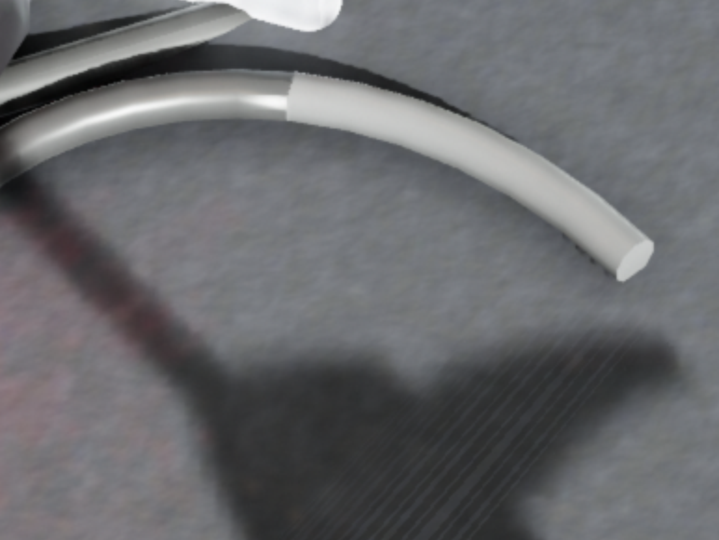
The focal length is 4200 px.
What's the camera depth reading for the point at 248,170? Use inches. 16.7 in
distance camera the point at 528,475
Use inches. 15.8 in
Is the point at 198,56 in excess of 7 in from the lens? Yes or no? yes
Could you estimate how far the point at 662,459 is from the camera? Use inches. 15.8 in
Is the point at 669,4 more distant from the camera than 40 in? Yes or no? no
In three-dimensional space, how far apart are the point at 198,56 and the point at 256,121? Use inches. 0.4 in
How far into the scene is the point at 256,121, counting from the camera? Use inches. 16.9 in
